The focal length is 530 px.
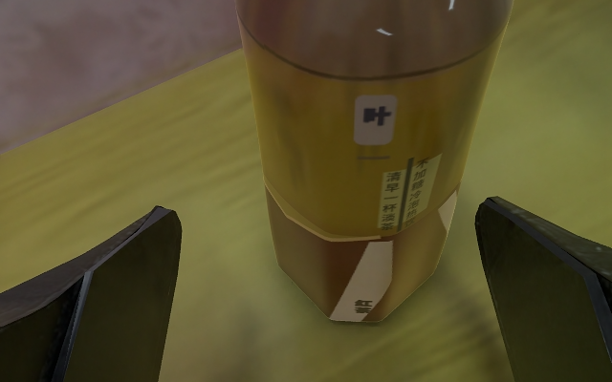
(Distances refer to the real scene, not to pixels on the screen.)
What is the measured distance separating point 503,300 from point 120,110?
0.233 meters

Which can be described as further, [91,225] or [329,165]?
[91,225]

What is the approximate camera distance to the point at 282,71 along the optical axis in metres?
0.115

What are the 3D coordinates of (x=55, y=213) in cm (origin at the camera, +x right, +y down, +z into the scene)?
(-12.1, 1.1, 25.5)

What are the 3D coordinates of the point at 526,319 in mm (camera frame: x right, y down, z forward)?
(49, 29, 119)

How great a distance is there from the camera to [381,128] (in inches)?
4.68

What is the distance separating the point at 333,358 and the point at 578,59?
0.720ft

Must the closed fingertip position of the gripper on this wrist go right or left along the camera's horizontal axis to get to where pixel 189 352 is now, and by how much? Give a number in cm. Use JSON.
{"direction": "left", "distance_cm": 5.2}

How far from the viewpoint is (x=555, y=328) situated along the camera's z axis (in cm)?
10.4

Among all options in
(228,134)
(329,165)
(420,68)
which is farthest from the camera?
(228,134)

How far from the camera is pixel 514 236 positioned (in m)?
0.121

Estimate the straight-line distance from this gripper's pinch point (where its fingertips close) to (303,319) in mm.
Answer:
89

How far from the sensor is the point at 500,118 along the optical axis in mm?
276

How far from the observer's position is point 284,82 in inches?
4.62

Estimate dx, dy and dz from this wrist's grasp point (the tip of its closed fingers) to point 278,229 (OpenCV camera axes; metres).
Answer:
(-0.015, 0.012, 0.047)

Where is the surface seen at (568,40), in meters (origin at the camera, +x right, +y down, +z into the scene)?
(0.153, -0.088, 0.308)

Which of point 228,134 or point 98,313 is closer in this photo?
point 98,313

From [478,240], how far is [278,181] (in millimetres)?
61

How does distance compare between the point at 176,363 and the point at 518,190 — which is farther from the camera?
the point at 518,190

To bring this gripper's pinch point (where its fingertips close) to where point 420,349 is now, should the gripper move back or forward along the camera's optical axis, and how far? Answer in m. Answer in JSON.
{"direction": "forward", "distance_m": 0.063}

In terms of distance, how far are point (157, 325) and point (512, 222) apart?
0.089m

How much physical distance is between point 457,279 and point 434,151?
0.360ft

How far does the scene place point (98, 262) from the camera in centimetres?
10.7

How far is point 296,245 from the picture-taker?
186 mm

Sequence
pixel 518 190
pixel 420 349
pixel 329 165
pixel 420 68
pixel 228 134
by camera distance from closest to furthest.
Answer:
pixel 420 68
pixel 329 165
pixel 420 349
pixel 518 190
pixel 228 134

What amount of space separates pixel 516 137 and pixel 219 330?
0.173 metres

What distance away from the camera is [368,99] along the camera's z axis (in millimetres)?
112
